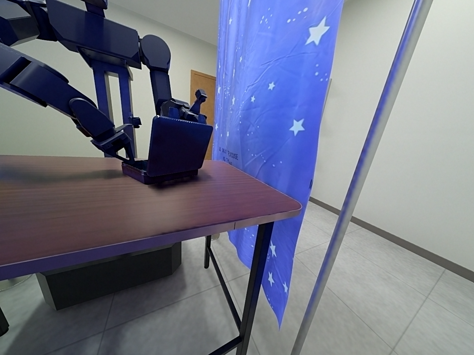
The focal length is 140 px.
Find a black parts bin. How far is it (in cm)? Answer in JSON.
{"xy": [185, 148], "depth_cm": 41.3}
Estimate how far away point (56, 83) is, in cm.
29.8
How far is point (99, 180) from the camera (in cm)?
38.0
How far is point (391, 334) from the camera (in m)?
0.74
